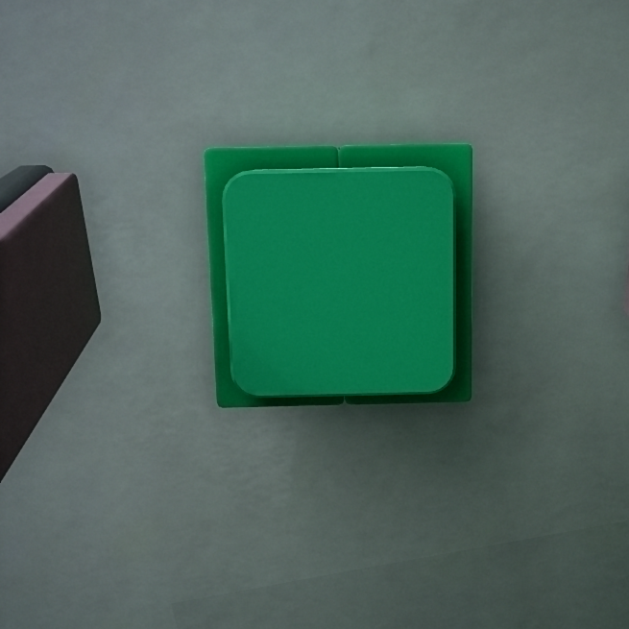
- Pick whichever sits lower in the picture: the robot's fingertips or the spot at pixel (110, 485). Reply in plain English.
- The spot at pixel (110, 485) is lower in the picture.
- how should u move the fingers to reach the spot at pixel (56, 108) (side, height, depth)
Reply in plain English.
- Roughly 0.048 meters to the left, 0.008 meters up and 0.034 meters forward.
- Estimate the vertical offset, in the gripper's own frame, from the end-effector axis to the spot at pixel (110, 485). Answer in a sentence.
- For the arm to point straight at the spot at pixel (110, 485), its up/down shift in the gripper frame is 0.054 meters down.
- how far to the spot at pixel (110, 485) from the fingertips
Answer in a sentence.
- The fingertips are 0.072 meters from the spot at pixel (110, 485).
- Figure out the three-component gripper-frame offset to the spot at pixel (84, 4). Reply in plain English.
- Should be 0.043 meters to the left, 0.023 meters up and 0.038 meters forward.
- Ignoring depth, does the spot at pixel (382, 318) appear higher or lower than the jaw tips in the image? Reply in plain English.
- The spot at pixel (382, 318) is lower in the image.
